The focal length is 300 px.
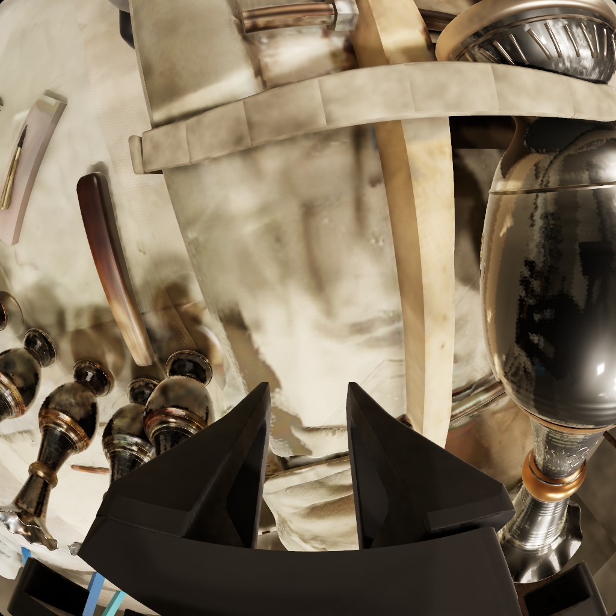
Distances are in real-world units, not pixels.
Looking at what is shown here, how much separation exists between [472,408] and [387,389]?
0.071 m

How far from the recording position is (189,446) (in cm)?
5.9

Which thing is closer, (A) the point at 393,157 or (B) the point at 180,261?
(A) the point at 393,157

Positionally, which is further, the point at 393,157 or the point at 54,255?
the point at 54,255

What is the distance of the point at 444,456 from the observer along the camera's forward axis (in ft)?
0.178

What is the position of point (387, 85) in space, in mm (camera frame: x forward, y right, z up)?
(62, 21, 59)

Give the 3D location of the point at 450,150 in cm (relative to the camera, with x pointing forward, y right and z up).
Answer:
(9.1, 5.3, 5.8)

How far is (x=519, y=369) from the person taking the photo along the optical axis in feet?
0.267

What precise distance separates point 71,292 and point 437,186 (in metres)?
0.484

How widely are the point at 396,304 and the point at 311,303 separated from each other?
0.043 m

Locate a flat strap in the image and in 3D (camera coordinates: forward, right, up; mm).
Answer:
(264, 124), at (77, -13, 55)

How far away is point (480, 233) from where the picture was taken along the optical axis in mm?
138

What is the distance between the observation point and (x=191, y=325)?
424 mm

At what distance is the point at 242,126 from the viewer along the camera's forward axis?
0.259 feet

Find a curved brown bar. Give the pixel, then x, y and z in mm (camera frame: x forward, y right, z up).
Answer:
(96, 231), at (302, -266, 97)

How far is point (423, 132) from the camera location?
0.087m

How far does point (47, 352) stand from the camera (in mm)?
361

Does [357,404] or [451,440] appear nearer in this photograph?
[357,404]

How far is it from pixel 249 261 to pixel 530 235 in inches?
4.09
